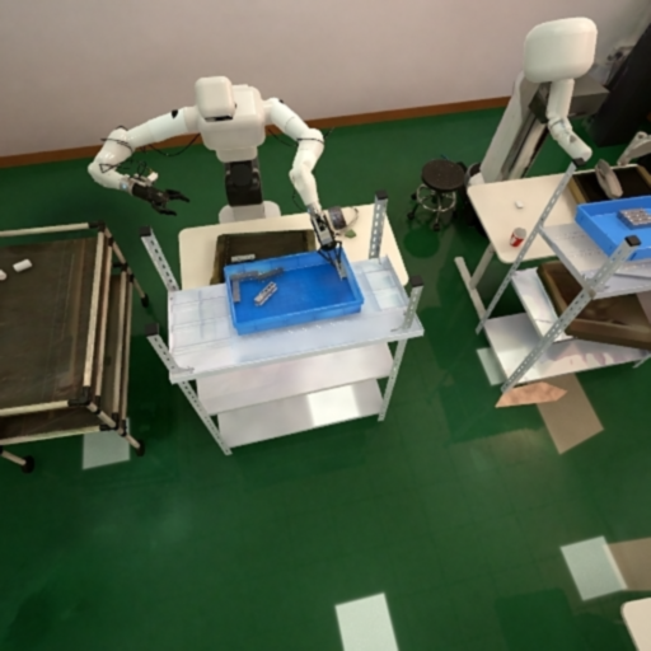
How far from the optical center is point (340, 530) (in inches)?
101.58

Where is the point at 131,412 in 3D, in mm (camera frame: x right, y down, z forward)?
(-1192, 535, 2879)

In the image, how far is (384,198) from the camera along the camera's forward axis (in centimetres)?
189.4

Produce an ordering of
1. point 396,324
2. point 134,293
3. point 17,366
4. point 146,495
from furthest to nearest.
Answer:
1. point 134,293
2. point 146,495
3. point 17,366
4. point 396,324

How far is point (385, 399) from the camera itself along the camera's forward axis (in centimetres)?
260.7

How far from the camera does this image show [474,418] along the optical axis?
292.1cm

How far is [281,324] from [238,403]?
52.9 centimetres

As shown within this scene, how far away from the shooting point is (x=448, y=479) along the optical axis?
2.732 meters

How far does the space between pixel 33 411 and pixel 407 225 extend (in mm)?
2787

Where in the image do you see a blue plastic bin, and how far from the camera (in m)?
(317, 282), 2.115 m

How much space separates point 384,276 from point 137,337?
184.2cm

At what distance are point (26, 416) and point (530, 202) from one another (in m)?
3.090

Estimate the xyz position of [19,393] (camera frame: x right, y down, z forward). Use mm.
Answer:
(-1399, 311, 2144)

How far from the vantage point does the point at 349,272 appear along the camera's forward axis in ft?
6.846

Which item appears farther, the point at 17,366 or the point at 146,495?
the point at 146,495

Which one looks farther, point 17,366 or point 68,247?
point 68,247

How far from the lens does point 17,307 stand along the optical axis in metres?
2.370

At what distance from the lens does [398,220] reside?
371.9cm
